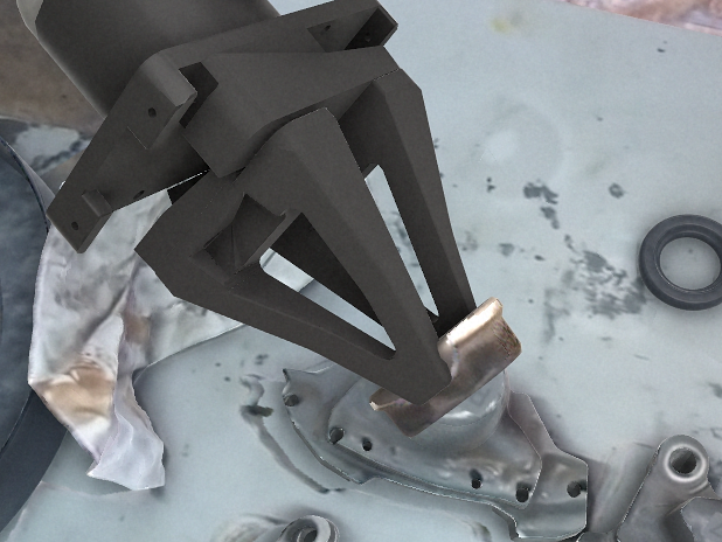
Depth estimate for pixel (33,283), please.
Looks like 49.8 centimeters.
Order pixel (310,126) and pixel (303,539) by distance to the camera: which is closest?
Closer: pixel (310,126)
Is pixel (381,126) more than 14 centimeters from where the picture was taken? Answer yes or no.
yes
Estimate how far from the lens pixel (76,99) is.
That's 54.8 centimeters.
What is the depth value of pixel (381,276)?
About 26.9 centimeters from the camera.
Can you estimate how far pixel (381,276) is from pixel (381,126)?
About 4.5 centimeters apart.
